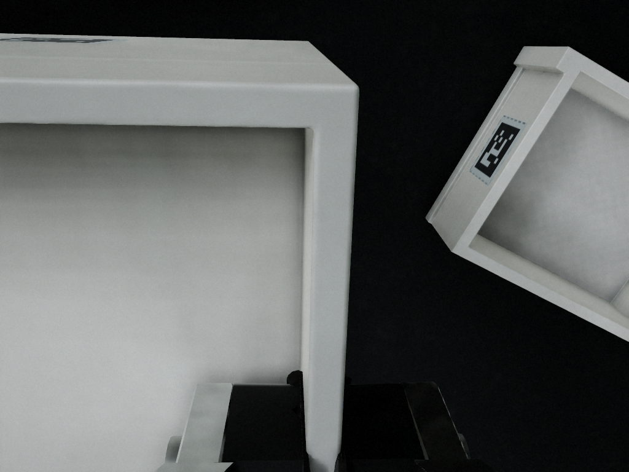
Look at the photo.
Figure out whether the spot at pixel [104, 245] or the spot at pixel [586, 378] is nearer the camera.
spot at pixel [104, 245]
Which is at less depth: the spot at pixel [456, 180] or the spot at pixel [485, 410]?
spot at pixel [456, 180]
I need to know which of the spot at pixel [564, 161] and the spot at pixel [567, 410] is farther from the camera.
spot at pixel [567, 410]
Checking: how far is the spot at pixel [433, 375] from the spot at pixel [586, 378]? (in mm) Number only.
78
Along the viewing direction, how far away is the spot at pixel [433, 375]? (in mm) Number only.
284
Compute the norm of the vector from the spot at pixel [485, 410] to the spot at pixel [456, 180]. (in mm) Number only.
125
